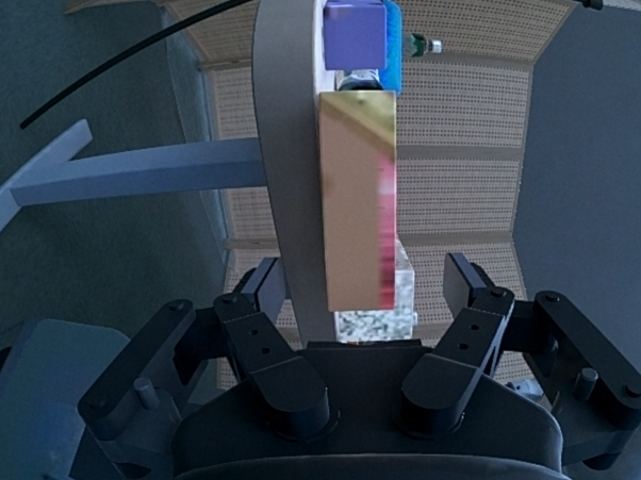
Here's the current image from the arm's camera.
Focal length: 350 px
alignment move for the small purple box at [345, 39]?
Left 0.9 cm; up 10.7 cm.
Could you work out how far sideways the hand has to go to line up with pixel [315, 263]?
Left 2.4 cm.
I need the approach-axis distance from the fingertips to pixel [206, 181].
Roughly 34.0 cm.
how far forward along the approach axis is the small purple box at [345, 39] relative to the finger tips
Roughly 2.4 cm.
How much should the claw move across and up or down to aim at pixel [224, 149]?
Left 21.2 cm; up 3.2 cm.
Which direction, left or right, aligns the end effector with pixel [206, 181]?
Left.
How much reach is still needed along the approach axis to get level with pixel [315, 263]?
Roughly 1.9 cm.
